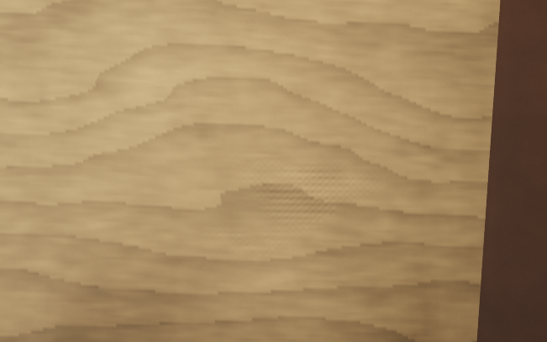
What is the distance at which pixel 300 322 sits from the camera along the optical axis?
0.104 m

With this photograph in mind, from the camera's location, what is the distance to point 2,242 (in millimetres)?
103

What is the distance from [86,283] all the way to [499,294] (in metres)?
0.060

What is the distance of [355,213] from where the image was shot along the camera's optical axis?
10.4 cm

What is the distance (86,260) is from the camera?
103mm

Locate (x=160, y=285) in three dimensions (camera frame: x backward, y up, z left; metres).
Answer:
(-0.103, -0.016, 0.016)

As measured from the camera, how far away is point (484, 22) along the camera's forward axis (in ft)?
0.343

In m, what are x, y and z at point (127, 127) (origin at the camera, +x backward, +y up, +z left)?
(-0.103, 0.006, 0.021)

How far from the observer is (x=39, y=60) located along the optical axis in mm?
103

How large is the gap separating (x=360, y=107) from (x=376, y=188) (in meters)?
0.012

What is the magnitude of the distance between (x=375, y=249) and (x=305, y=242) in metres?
0.010

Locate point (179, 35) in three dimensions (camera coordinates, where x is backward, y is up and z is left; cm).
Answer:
(-10.3, 1.9, 1.3)

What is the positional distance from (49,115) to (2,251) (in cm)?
2.0

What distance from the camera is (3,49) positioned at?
103mm

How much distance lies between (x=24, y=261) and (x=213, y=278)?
2.7 cm

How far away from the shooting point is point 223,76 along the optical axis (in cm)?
10.4

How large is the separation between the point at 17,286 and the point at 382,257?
0.052 m

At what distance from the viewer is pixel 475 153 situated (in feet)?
0.343
